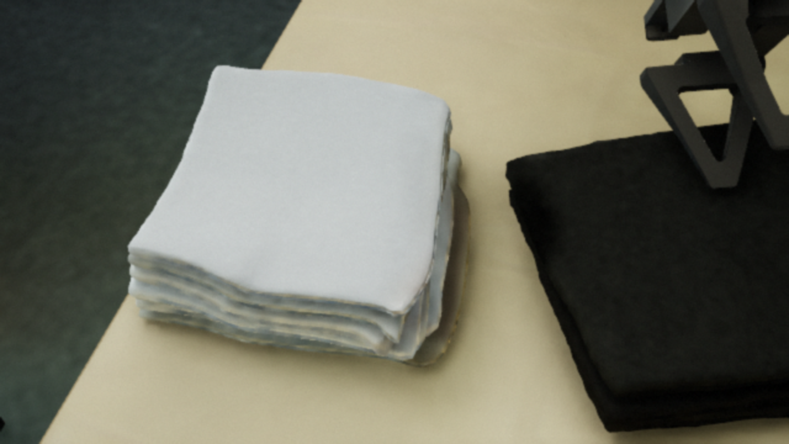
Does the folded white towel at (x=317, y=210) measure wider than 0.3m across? No.
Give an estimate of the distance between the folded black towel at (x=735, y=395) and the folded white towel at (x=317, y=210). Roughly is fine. Approximately 0.23m.
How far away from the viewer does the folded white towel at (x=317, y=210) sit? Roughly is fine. Approximately 0.53m.
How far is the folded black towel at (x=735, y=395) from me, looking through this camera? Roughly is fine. Approximately 0.48m.
